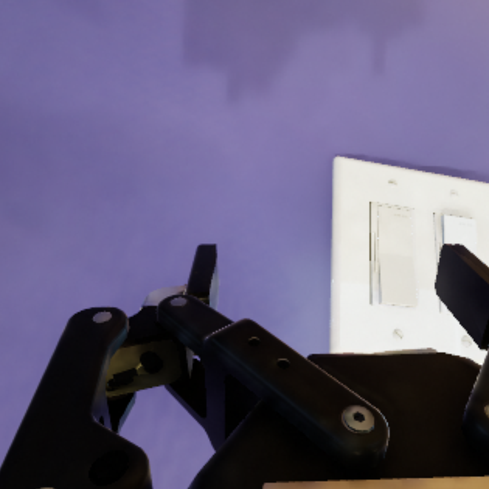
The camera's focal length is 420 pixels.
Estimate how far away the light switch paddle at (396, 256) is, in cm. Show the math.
Actual size ≈ 6.3 cm
Edge pixels: (395, 208), (398, 305)
Size in the image = √((398 − 395)² + (305 − 208)²) = 97 px
Depth = focal length × actual size ÷ size in the image = 420 × 6.3 ÷ 97 = 27.3 cm
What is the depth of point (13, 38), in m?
0.243
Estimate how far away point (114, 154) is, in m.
0.238
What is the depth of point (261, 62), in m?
0.285
